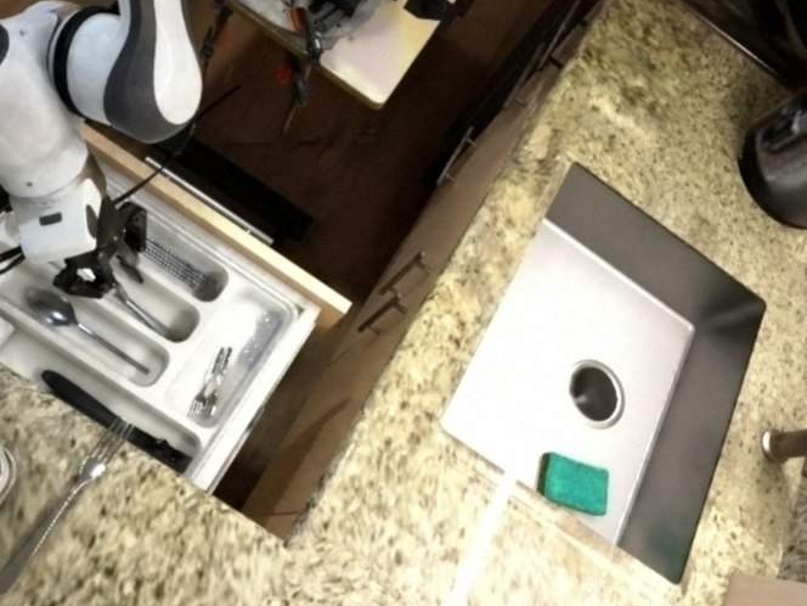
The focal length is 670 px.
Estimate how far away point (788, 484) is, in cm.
95.8
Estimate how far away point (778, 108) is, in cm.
107.5
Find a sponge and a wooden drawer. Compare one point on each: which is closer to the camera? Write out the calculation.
Sponge: at (574, 492), depth ≈ 99.6 cm
Wooden drawer: at (306, 298), depth ≈ 89.5 cm
Depths: 89.5 < 99.6
Answer: wooden drawer
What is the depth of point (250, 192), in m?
1.674
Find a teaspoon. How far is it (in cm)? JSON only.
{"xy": [50, 310], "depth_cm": 82.8}
